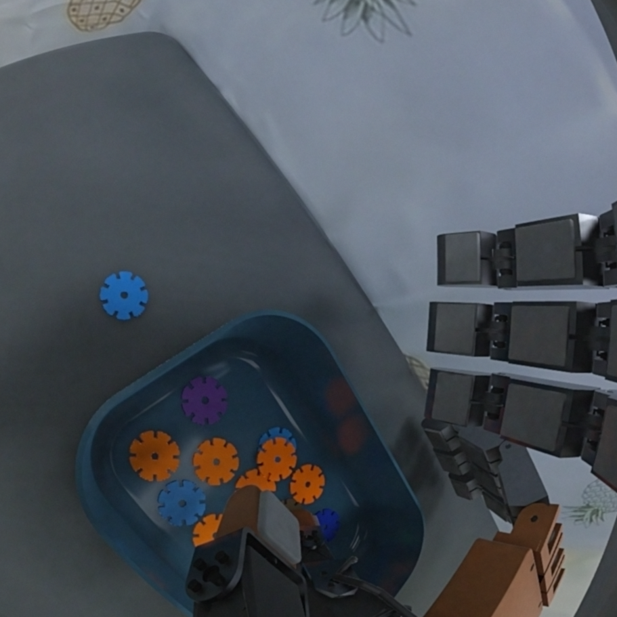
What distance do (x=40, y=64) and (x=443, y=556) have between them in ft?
2.216

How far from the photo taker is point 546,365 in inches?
5.00

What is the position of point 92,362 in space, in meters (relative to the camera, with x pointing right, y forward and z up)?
(-0.130, 0.172, -0.032)

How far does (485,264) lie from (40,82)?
358mm

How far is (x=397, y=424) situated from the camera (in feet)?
1.025

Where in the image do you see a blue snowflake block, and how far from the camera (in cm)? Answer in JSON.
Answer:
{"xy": [194, 506], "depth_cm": 18.1}

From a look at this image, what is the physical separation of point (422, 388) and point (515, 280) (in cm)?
22.4

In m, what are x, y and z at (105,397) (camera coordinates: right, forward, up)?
(-0.121, 0.172, -0.053)

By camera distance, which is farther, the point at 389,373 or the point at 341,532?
the point at 389,373

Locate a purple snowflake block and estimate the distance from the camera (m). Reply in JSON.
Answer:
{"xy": [196, 383], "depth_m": 0.205}

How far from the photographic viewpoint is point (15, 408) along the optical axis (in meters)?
0.136

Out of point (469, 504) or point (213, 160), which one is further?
point (469, 504)

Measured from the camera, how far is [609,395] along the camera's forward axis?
9.5cm

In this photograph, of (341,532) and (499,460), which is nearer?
(499,460)

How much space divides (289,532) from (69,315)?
172mm

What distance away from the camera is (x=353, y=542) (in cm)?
24.4

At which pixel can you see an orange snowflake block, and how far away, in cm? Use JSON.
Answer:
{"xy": [309, 473], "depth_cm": 23.6}

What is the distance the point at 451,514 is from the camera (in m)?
0.338

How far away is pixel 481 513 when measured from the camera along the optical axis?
38.2 cm

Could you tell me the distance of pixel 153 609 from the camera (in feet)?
0.467

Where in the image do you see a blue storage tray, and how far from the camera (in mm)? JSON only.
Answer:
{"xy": [288, 391], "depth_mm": 241}
